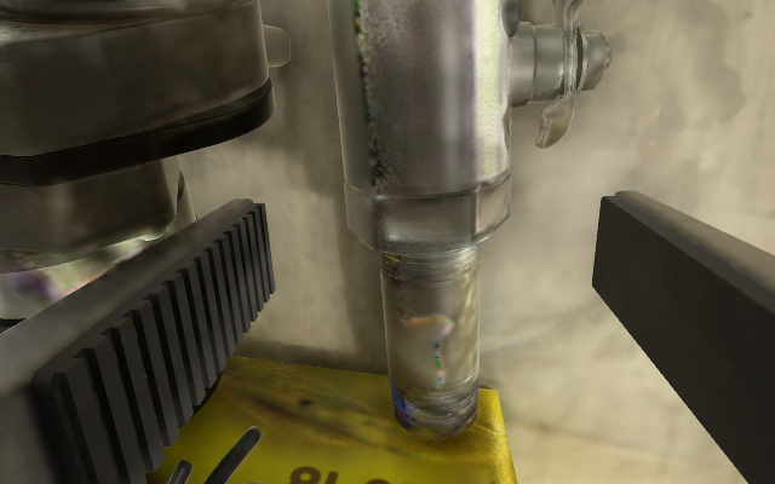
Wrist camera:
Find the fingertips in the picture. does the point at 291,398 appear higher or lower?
lower
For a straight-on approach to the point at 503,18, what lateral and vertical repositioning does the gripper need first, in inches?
0.6 inches to the right and 1.8 inches up
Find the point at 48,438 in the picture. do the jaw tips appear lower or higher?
higher
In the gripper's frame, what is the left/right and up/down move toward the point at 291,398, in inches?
1.8 inches to the left and 2.8 inches down
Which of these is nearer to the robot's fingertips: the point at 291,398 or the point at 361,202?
the point at 361,202
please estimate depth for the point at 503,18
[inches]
4.1 inches
